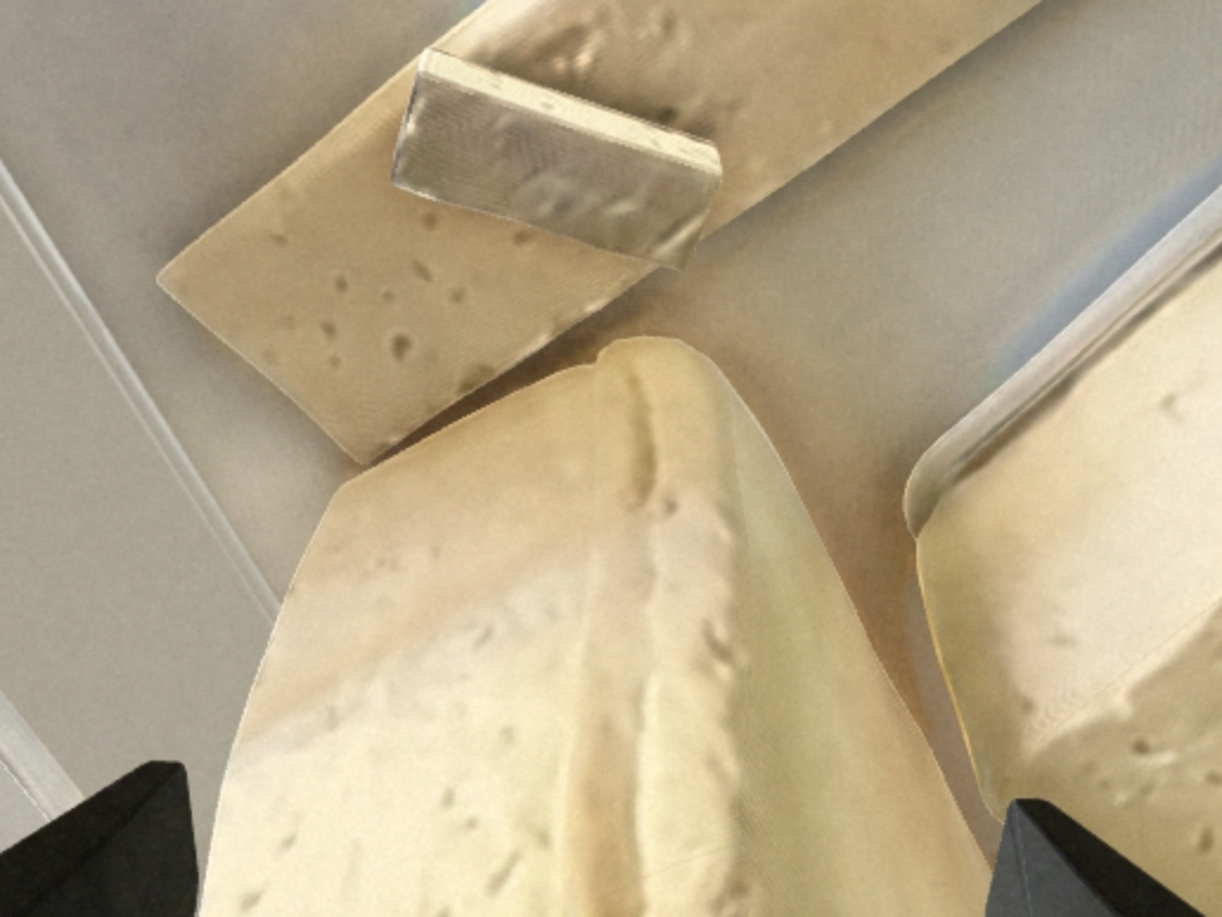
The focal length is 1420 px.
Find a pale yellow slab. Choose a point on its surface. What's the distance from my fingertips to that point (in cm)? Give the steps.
Where the fingertips would meet: pixel (596, 839), depth ≈ 11.6 cm
Pale yellow slab: pixel (654, 193), depth ≈ 21.8 cm
Forward = object depth − fingertip depth = 21.8 − 11.6 = 10.2 cm
Right of the fingertips ≈ 0.7 cm
Down from the fingertips ≈ -7.3 cm
Total distance = √(forward² + right² + down²) = √(10.2² + 0.7² + (-7.3)²) = 12.6 cm
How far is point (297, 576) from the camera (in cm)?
23.9
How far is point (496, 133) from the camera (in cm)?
21.2
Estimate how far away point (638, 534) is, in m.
0.196
